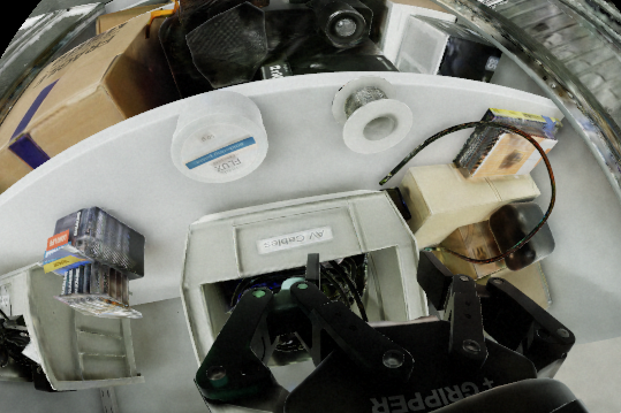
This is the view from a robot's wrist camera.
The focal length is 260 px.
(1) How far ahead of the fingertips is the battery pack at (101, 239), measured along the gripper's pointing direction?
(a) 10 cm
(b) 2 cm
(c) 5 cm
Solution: b
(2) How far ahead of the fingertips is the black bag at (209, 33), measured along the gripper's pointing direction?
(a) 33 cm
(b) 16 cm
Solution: b
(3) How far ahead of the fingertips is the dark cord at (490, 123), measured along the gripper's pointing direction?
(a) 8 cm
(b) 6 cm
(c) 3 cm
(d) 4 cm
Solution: b
